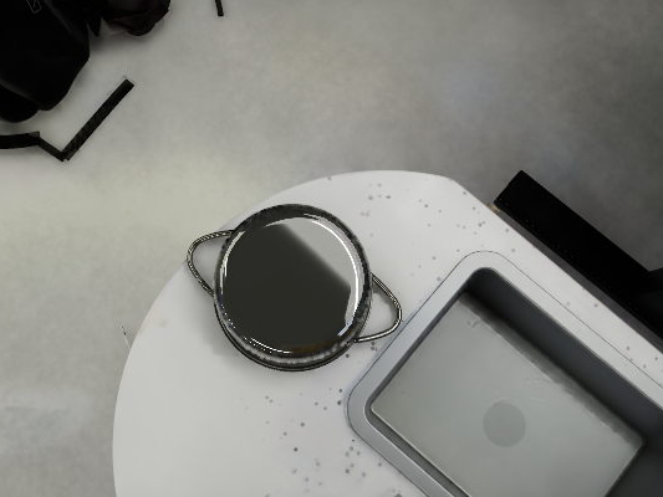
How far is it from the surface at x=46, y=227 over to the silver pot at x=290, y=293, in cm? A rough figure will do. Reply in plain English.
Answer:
In the real scene, the surface at x=46, y=227 and the silver pot at x=290, y=293 are separated by 78 centimetres, point to point.
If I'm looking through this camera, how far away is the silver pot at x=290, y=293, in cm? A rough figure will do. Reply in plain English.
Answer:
The picture puts the silver pot at x=290, y=293 at a depth of 49 centimetres.
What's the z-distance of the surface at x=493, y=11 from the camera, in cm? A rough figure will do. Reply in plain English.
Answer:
Along the camera's viewing axis, the surface at x=493, y=11 is 124 centimetres out.
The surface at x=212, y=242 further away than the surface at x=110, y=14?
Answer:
No.
